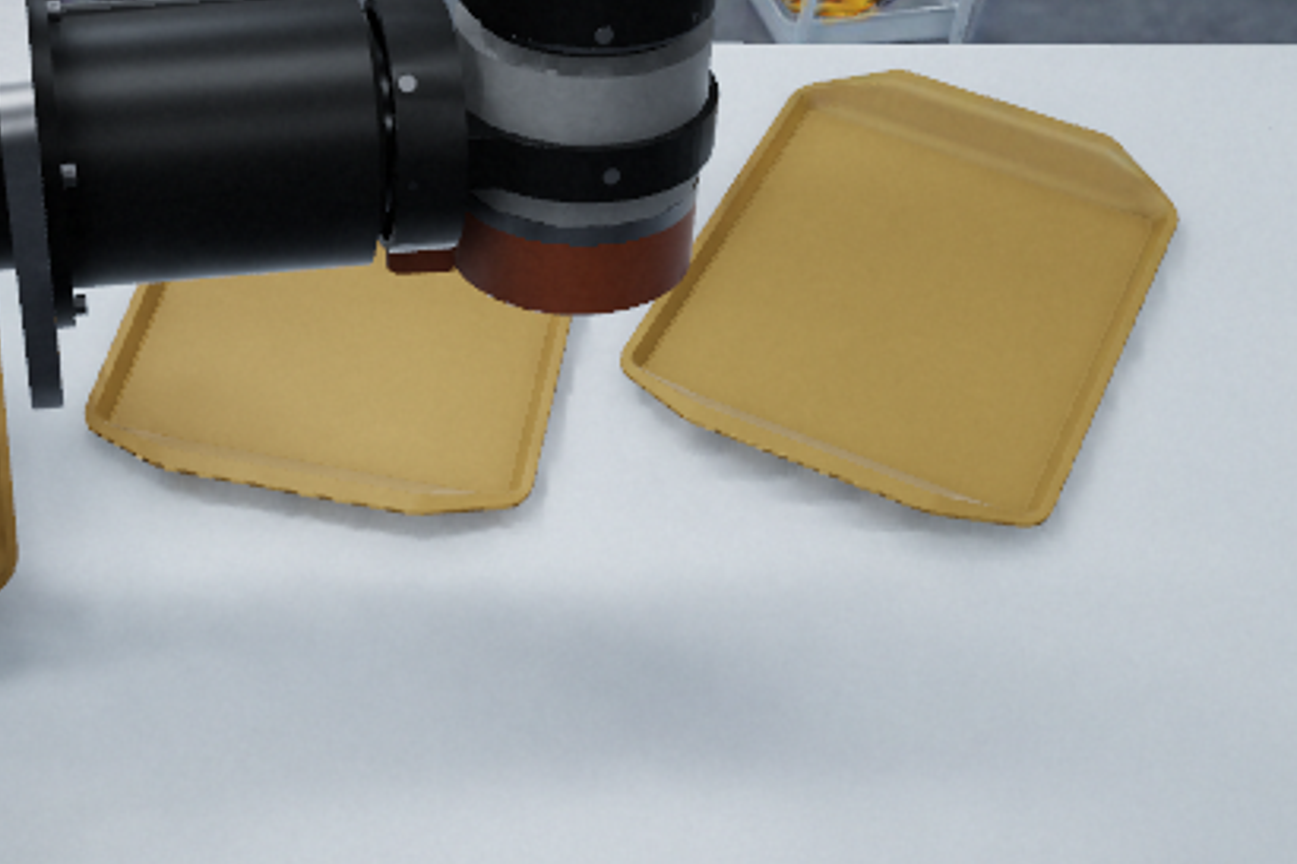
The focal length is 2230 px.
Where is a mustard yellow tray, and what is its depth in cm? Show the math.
Location: (956, 302)
Edges: (721, 201), (1113, 372)
Size in pixels = √((1113 − 721)² + (372 − 201)²) = 428 px
Actual size ≈ 31.1 cm
Distance from the camera = focal length × actual size / size in pixels = 2230 × 31.1 / 428 = 162.0 cm
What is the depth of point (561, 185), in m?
1.03
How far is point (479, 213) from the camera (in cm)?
106.8
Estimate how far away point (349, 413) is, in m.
1.54
